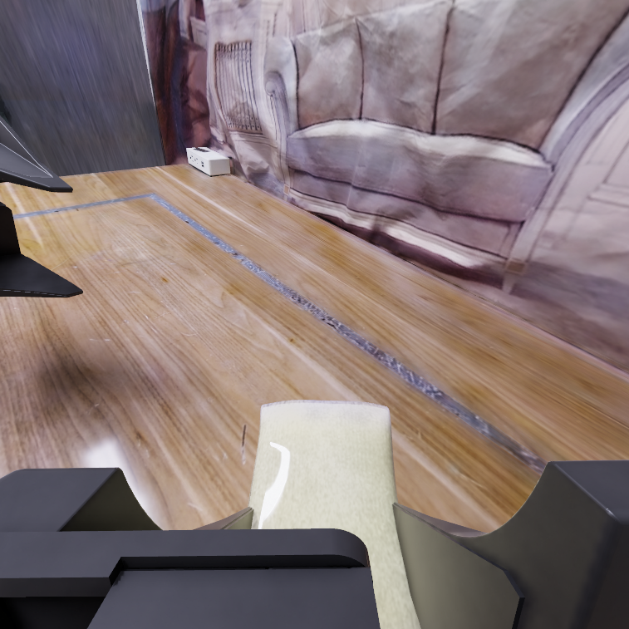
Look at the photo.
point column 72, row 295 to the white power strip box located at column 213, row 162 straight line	29.8 inches.
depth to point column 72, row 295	8.3 inches.
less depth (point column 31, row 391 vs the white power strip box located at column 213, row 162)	Point column 31, row 391.
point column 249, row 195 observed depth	29.9 inches.
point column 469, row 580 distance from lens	2.7 inches.
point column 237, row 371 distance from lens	13.2 inches.
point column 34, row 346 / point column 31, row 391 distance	2.7 inches.
